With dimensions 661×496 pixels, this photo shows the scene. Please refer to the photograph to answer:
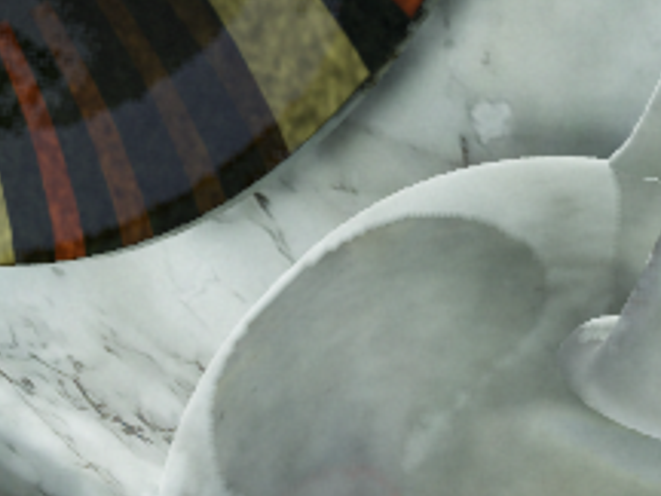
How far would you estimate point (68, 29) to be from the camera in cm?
17.1

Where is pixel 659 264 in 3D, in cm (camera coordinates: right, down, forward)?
(2.3, 0.1, 7.3)

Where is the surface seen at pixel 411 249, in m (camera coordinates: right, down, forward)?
(0.009, 0.000, 0.114)

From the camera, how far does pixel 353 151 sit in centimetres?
17.6

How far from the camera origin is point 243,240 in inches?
7.50

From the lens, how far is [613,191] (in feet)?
0.40

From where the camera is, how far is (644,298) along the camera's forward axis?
0.241 feet

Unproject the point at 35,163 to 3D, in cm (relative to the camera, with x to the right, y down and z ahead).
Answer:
(-5.4, -1.5, 18.3)

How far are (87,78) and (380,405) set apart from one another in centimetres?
10.1

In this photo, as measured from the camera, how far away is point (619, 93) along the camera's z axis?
0.519 feet

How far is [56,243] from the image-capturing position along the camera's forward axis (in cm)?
18.4

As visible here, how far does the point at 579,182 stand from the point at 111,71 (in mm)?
85

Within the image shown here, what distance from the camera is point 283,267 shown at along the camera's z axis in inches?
7.50

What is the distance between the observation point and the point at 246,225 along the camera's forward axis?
18.9 centimetres
